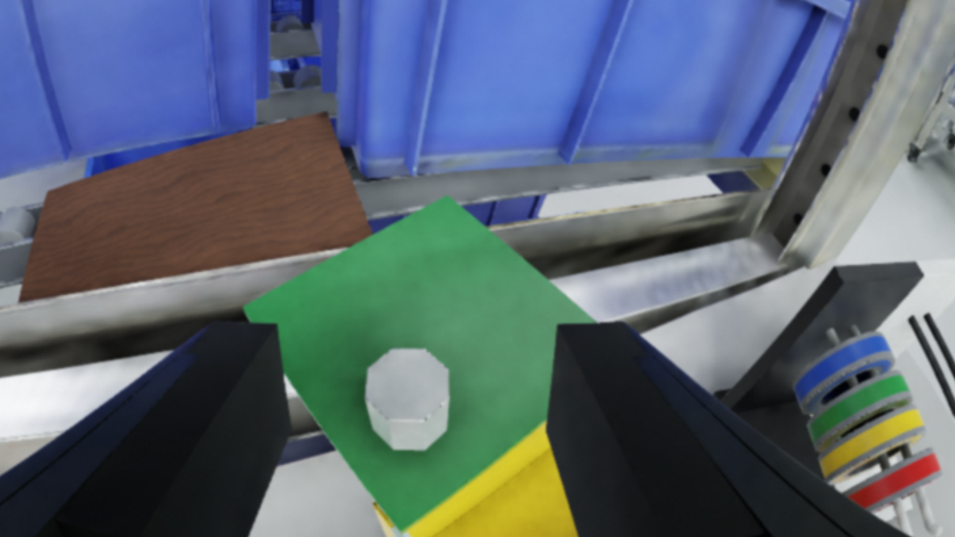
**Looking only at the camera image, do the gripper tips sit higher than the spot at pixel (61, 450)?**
yes

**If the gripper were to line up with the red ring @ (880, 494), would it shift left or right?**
right

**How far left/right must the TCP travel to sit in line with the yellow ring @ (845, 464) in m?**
right: 0.149

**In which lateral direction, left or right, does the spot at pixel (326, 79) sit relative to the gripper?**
left

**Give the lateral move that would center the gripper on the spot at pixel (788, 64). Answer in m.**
right: 0.276

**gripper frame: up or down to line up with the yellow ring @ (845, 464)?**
down

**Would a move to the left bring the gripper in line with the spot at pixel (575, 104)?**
no

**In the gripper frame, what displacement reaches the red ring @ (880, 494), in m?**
right: 0.153, down: 0.067 and forward: 0.016

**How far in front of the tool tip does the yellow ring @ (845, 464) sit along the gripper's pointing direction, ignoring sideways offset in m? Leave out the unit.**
0.034

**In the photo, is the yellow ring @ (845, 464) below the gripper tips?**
yes

